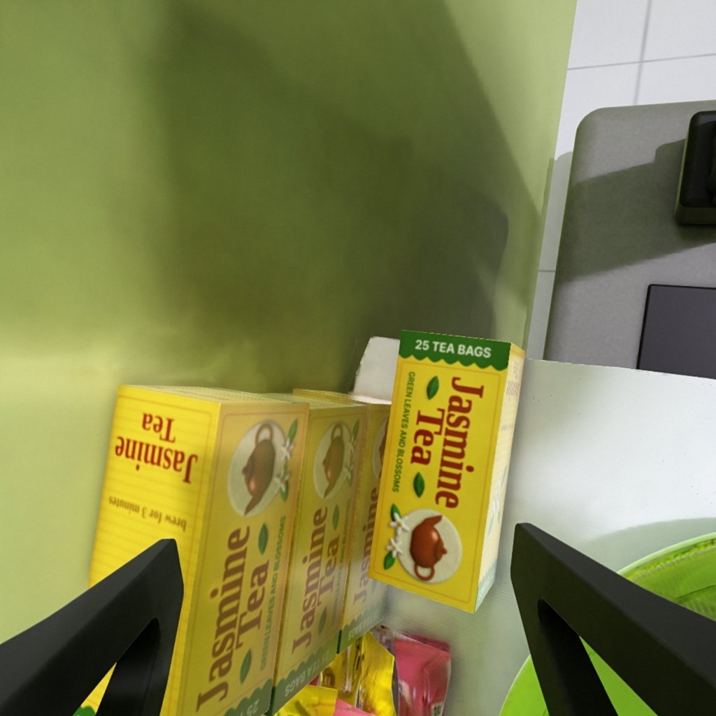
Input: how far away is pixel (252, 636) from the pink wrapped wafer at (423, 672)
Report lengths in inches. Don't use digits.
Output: Six inches.
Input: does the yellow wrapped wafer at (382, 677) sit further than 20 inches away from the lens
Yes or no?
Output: No.
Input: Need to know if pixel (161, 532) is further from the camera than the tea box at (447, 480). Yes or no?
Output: No.
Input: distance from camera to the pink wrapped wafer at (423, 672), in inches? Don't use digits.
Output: Twelve inches.
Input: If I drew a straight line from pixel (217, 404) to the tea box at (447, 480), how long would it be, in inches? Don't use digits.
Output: Six inches.
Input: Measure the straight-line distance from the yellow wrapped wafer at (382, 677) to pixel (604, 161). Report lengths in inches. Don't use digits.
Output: Thirty-two inches.
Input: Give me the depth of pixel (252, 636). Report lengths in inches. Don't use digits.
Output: Nine inches.
